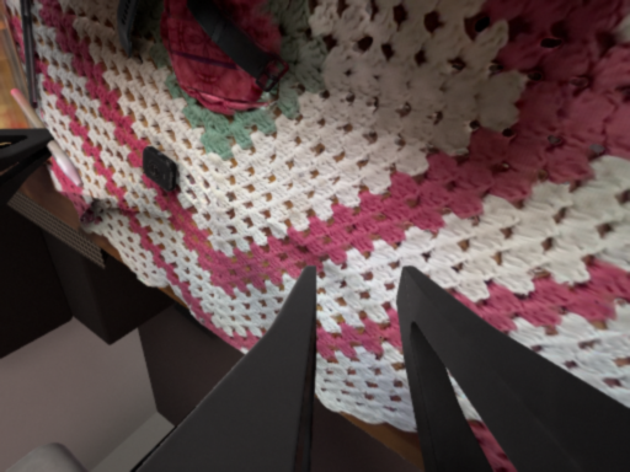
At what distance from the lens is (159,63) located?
30.1 centimetres

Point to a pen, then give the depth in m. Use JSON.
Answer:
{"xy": [58, 155], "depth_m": 0.262}

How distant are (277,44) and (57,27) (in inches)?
11.42

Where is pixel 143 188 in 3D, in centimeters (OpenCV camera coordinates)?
(-20.2, -5.6, 40.0)

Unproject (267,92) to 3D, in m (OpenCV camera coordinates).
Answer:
(-0.035, -0.107, 0.254)

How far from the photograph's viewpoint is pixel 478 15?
17.1cm

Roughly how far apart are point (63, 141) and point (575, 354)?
59.1 cm

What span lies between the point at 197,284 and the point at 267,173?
0.204 m

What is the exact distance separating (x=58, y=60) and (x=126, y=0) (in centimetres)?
17.8

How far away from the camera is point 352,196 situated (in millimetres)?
253

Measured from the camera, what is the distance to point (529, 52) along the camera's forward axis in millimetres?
166

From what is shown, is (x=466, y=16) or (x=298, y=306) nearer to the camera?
(x=298, y=306)

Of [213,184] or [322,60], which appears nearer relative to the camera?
[322,60]

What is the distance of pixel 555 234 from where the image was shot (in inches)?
7.49

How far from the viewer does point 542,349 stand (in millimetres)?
221

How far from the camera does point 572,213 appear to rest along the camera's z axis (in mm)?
180

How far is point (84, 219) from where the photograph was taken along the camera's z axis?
0.518 metres

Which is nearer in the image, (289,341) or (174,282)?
(289,341)

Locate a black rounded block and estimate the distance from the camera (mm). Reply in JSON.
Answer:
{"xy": [158, 167], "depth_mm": 345}
